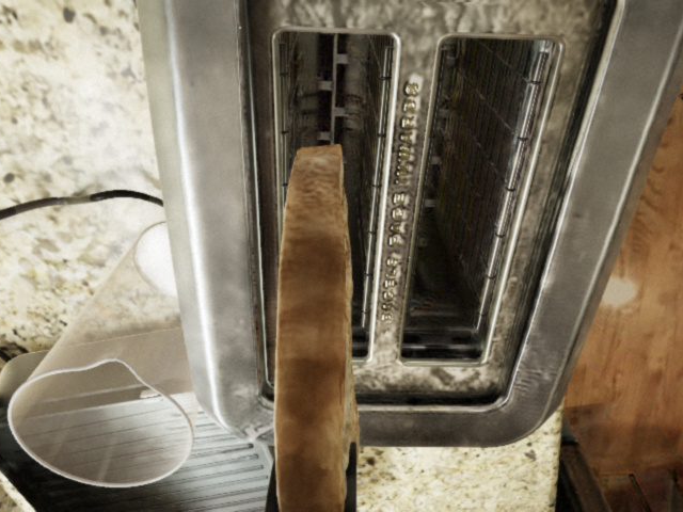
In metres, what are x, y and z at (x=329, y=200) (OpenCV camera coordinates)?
(-0.003, -0.012, 0.109)

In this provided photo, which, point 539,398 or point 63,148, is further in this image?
point 63,148

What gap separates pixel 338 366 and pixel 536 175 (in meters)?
0.14

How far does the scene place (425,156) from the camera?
0.641 feet

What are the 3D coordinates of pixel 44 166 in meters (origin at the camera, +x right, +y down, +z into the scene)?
(-0.223, -0.067, 0.392)

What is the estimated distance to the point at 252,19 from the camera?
169 mm

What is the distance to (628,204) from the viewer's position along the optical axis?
194 millimetres

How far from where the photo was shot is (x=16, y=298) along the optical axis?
0.46 metres

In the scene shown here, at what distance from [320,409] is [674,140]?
1.56 m

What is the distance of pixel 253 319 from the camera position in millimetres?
222

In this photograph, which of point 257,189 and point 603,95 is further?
point 257,189

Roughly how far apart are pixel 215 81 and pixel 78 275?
34.1 cm

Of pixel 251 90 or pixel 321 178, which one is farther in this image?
pixel 251 90

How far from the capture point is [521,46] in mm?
226

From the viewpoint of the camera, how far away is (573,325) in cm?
22.2

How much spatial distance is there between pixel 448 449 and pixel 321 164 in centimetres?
53.0

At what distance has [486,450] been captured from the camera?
58.0 cm
